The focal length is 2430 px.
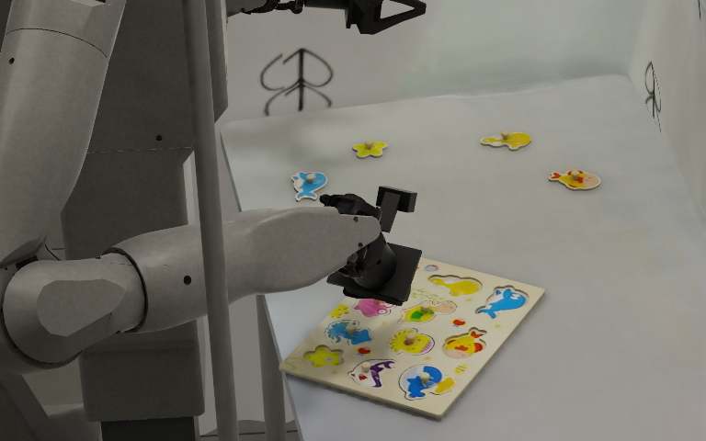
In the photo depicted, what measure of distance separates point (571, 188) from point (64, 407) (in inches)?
31.39

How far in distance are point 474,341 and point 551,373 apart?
111mm

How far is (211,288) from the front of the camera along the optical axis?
87.30 inches

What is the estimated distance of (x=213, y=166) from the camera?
7.056ft

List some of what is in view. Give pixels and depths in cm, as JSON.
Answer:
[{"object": "wooden knob puzzle board", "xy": [436, 282], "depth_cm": 308.7}]

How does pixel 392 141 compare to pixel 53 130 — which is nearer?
pixel 53 130

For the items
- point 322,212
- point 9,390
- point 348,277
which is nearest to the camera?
point 322,212

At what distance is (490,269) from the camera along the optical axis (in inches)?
122.55

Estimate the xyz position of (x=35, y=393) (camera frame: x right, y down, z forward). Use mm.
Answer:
(-545, 297, 4171)

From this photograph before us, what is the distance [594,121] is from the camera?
341.9cm

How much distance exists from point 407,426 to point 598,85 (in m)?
0.845

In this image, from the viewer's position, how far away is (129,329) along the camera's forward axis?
258.6 centimetres

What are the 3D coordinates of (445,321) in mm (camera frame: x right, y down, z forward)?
(114, 125, 3008)

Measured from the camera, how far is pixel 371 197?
3269 millimetres

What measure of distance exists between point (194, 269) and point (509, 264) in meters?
0.639

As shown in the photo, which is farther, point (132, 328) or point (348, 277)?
point (348, 277)

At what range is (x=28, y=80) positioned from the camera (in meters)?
2.527

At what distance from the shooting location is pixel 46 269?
2498 millimetres
